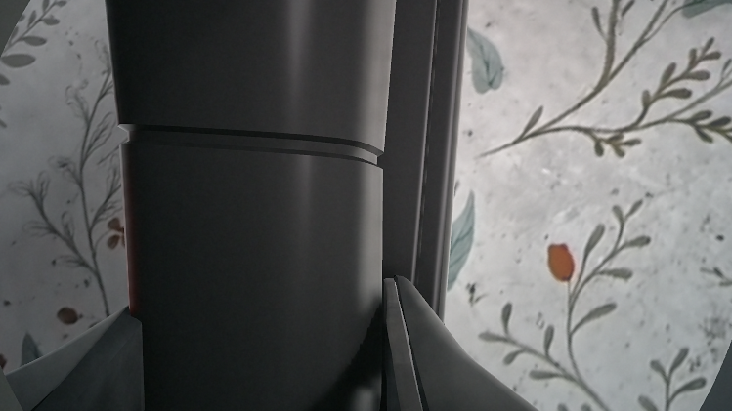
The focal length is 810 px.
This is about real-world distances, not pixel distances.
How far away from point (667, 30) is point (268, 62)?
19.6 centimetres

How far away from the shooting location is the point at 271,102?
80 mm

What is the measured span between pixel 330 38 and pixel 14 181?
0.800 feet

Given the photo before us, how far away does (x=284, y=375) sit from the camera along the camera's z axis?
8.7cm

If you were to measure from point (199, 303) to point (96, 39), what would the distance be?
23.0 cm

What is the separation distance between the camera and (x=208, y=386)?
0.293ft

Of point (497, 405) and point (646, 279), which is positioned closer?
point (497, 405)

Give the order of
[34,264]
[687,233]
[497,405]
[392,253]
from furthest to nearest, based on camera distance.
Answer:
[34,264]
[687,233]
[392,253]
[497,405]

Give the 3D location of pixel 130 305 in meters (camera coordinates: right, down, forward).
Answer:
(-0.026, 0.011, 0.091)

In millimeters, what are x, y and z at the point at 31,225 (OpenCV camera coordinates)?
(-117, 7, 284)

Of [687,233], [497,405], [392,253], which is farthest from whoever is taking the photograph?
[687,233]

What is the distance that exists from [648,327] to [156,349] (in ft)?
0.572

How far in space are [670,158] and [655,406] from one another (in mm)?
71

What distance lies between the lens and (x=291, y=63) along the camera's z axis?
7.8 cm

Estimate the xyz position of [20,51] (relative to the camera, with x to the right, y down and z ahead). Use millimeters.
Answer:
(-127, -57, 298)

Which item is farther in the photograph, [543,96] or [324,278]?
[543,96]

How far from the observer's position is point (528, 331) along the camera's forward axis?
0.779 feet

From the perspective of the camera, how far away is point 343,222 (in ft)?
0.276

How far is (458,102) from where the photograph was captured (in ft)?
0.414

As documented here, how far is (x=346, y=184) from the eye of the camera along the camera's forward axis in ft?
0.274

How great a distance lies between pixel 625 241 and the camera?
0.235m

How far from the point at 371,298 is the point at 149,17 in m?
0.039

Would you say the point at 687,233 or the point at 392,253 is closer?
the point at 392,253
